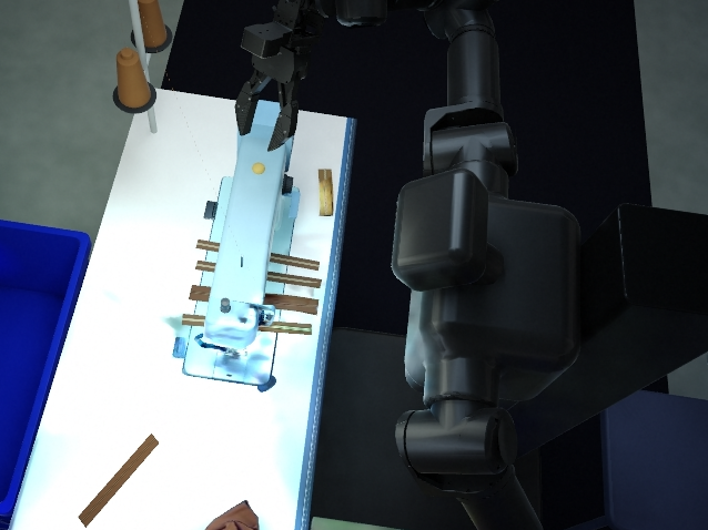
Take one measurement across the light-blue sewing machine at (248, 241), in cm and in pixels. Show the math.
Physical span ≈ 17.9 cm
Edges: (210, 235), (290, 248)
Apparent span = √((290 − 210)² + (248 − 235)²) = 81 px
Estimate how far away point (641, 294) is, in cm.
87.1
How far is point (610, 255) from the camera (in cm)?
91.9
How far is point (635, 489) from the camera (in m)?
1.66
